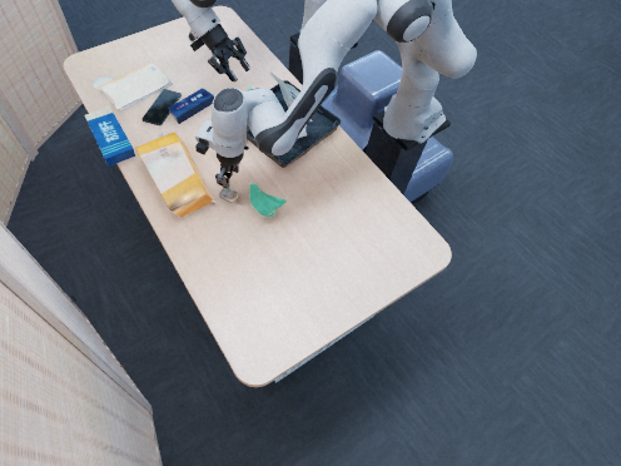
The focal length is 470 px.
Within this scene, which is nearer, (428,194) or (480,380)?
(480,380)

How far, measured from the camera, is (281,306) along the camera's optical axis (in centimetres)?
125.9

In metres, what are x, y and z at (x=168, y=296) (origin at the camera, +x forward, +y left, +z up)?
(1.991, 0.609, -0.265)

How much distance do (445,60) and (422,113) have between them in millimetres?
252

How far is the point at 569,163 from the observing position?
2.556 meters

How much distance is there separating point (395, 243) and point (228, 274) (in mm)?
487

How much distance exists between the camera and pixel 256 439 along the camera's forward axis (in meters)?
1.756

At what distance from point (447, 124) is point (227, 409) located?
130.7 centimetres

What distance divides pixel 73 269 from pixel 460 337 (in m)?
1.677

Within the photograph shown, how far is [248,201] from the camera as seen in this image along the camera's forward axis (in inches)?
55.66

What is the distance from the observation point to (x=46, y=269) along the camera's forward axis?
1997mm

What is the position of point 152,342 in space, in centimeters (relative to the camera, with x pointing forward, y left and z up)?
(188.9, 64.2, -43.7)

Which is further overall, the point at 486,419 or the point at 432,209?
the point at 432,209

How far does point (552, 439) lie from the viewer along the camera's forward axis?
1.860 meters

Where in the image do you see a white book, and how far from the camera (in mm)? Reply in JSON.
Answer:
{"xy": [128, 92], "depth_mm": 1583}

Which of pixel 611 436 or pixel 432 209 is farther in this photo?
pixel 432 209

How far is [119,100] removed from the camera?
156.0 centimetres

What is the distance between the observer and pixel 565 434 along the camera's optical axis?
1874mm

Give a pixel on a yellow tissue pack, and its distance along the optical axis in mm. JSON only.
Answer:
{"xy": [185, 192], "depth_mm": 1329}
